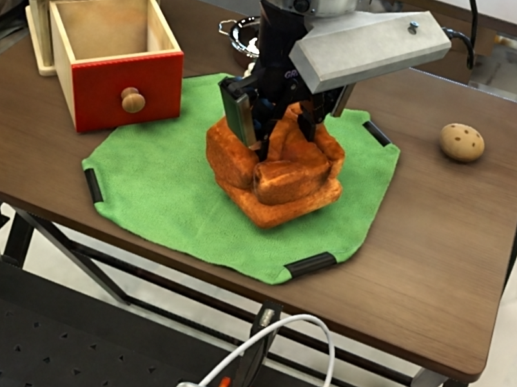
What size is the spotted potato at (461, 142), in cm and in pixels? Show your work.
Actual span ≈ 5.2 cm
Opposite edges: (439, 137), (484, 148)
Span in the image = √((484 − 439)² + (148 − 137)²) = 46 px
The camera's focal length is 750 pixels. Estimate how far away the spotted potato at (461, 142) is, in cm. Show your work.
Distance = focal length × actual span ÷ span in the image = 750 × 5.2 ÷ 46 = 84.8 cm
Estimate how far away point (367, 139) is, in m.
0.868
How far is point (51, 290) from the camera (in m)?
0.641
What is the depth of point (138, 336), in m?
0.619
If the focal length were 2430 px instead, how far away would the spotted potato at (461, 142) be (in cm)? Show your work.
Distance = focal length × actual span ÷ span in the image = 2430 × 5.2 ÷ 46 = 274.7 cm
